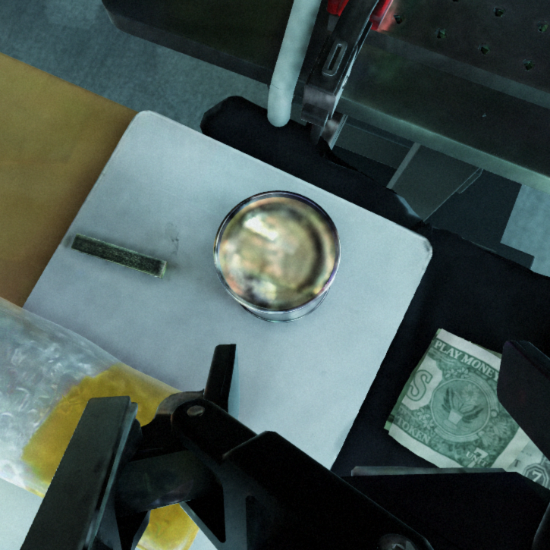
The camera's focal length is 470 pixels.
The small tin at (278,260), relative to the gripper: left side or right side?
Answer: Left.
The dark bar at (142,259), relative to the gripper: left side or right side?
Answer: Left.
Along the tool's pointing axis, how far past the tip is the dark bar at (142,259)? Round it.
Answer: 11 cm.
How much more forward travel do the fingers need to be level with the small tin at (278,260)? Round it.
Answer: 6 cm.
